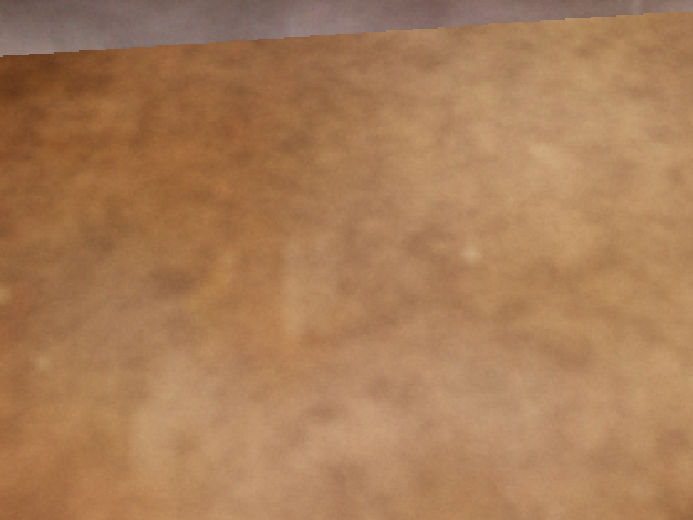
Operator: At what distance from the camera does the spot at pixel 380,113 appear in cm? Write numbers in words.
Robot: Eighty-one centimetres.
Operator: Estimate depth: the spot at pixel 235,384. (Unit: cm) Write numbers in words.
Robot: Sixty-six centimetres.
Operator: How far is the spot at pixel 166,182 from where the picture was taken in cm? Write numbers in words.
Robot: Seventy-seven centimetres.
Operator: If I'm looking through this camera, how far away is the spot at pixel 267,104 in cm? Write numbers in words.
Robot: Eighty-two centimetres.
